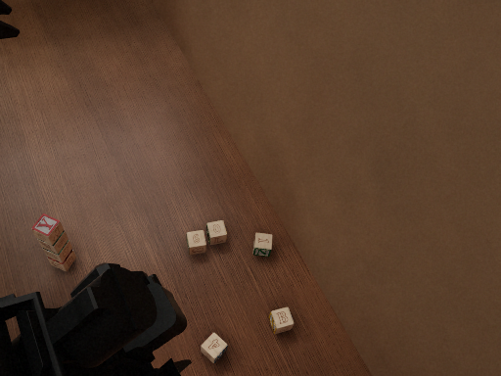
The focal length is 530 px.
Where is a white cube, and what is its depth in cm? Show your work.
Location: (195, 243)
Edge pixels: (194, 231), (198, 253)
Apparent span = sqrt((198 - 194)^2 + (253 - 231)^2) = 22 px
Physical span: about 3.9 cm
Distance from the camera = focal length * physical span / apparent span = 530 * 3.9 / 22 = 94.0 cm
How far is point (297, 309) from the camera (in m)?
0.876
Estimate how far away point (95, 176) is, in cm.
97.5
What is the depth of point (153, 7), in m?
1.234
